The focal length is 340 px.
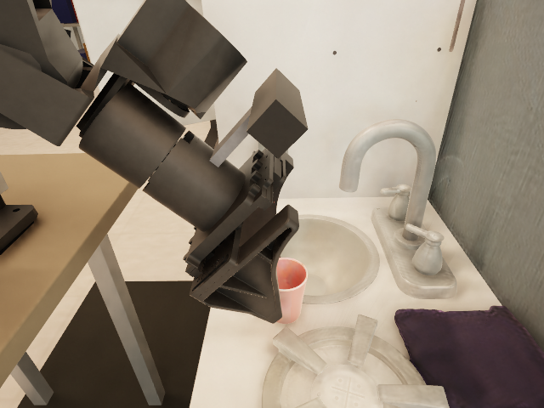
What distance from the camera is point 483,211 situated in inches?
15.04

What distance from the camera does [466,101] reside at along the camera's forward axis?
41.4 centimetres

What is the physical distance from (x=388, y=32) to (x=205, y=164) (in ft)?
0.990

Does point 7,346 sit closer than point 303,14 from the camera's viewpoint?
Yes

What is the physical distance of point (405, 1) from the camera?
38.7 centimetres

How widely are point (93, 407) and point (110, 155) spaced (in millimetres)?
776

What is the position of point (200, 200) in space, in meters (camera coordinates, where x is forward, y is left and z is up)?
(0.241, 0.051, 0.003)

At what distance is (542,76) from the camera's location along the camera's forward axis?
293 millimetres

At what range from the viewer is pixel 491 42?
36.3 cm

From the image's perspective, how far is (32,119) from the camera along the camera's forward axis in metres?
0.187

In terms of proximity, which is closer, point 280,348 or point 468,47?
point 280,348

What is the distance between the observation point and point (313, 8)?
1.287 feet

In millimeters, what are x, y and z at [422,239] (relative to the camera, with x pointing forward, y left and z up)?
(406, -179, -42)

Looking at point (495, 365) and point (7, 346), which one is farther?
point (495, 365)

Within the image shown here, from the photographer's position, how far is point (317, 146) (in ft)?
1.587

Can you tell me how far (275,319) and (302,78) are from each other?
295 millimetres

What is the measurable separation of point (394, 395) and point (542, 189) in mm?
213
